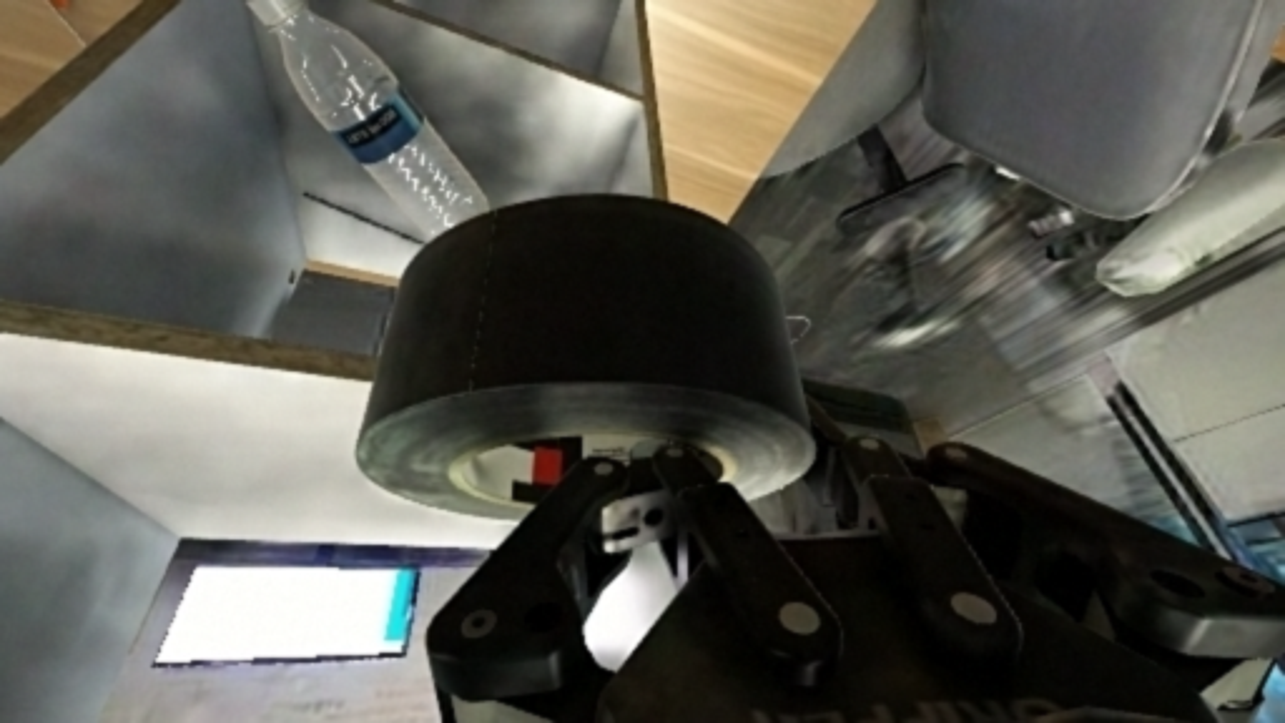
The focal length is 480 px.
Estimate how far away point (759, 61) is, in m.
0.686
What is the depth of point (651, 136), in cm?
38.7
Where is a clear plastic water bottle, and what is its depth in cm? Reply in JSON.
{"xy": [435, 182], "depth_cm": 39.9}
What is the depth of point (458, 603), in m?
0.078
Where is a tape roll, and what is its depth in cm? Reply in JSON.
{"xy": [528, 390], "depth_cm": 9.0}
